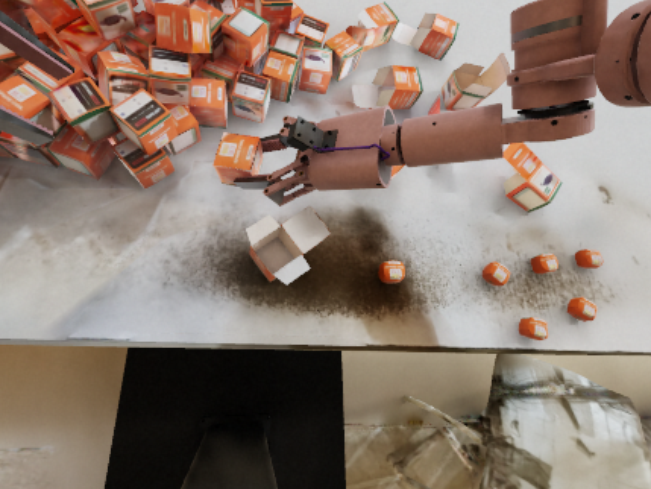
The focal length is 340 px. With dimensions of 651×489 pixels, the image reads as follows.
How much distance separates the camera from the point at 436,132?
0.302 meters

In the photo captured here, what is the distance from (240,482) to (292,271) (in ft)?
1.082

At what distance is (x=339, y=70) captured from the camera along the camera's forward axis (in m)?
0.563

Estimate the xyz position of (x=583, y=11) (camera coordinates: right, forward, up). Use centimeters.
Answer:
(17.4, 22.5, 16.0)

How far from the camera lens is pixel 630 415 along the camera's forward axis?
0.917 m

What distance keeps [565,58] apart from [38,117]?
520 mm

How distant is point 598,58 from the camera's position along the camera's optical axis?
201 millimetres

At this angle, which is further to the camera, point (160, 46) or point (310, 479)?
point (310, 479)

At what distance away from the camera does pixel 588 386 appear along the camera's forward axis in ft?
2.967

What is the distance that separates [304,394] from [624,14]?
3.089 ft

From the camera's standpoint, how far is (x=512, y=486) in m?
0.790

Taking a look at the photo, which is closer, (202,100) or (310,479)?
(202,100)

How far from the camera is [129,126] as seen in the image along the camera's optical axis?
0.377 meters

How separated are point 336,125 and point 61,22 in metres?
0.375

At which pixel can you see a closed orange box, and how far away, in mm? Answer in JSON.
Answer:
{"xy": [339, 43], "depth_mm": 547}

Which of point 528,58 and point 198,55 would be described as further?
point 198,55

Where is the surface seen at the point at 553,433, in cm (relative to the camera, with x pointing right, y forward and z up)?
(52.4, 83.7, -43.1)

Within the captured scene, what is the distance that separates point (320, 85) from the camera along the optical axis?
1.802 feet
